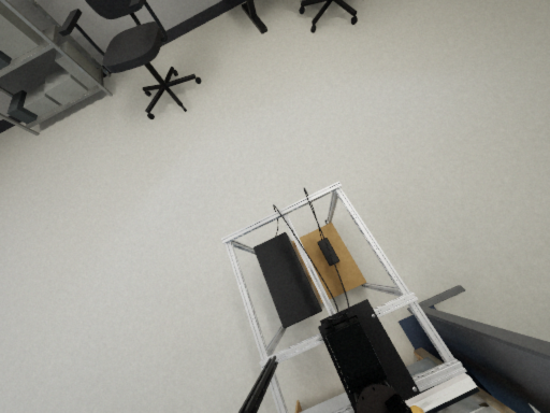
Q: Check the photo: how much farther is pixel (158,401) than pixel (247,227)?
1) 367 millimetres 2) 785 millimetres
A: 1)
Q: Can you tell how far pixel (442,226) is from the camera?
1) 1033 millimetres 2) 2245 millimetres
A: 1)
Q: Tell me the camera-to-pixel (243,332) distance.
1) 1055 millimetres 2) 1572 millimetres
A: 1)
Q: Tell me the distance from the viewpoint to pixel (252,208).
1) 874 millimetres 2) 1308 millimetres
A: 2)
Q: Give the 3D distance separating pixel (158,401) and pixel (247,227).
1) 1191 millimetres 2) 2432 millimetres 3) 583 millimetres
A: 1)
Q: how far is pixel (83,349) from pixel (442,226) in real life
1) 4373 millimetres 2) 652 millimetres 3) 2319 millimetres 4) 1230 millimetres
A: 3)
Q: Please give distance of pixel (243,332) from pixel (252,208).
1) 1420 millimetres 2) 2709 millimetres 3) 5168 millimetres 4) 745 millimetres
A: 4)
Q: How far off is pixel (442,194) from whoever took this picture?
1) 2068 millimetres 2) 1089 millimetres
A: 2)
